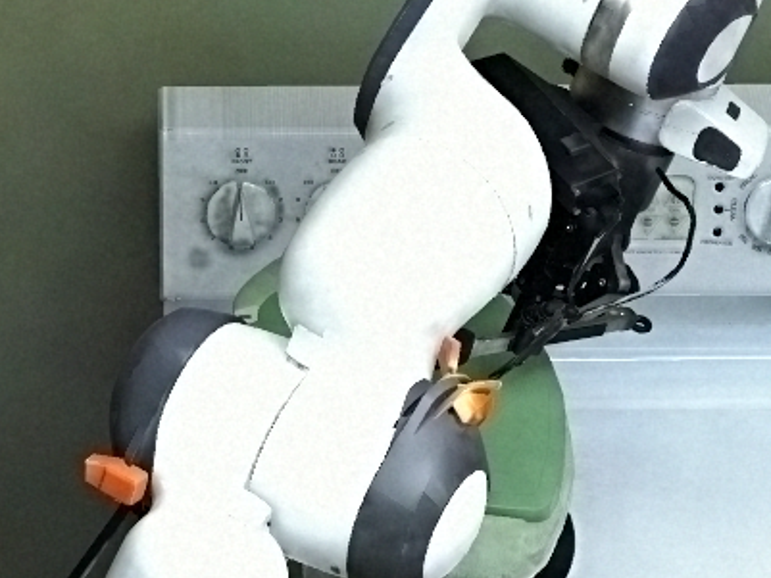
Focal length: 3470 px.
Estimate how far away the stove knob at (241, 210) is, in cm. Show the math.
Actual size ≈ 5.1 cm
Edges: (241, 180), (241, 247)
Size in the image = 247 - 180 = 67 px
Depth = focal length · actual size / size in the image = 3470 · 5.1 / 67 = 264.1 cm
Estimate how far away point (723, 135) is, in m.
2.18
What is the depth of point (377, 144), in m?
1.91
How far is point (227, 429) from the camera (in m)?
1.87
